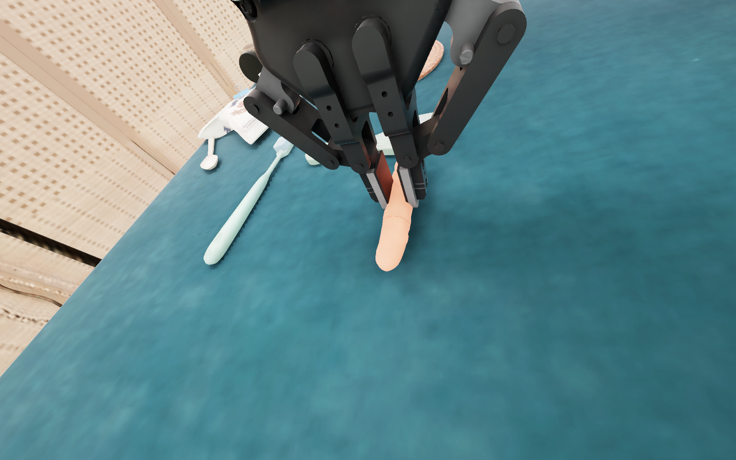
Query: Measure the straight-line distance from the light green toothbrush at column 245, row 205 to the light stand at column 15, row 229. Use a full sentence.
Result: The Euclidean distance from the light green toothbrush at column 245, row 205 to the light stand at column 15, row 229 measures 23.3 inches.
Query: What's the depth of the light stand at column 15, row 229 in this frame? Use a full sentence.
Result: The z-distance from the camera to the light stand at column 15, row 229 is 18.1 inches.
Query: What's the z-distance of the spot at column 176, row 213 from the camera? Use a full sentence.
Result: The depth of the spot at column 176, row 213 is 12.7 inches.
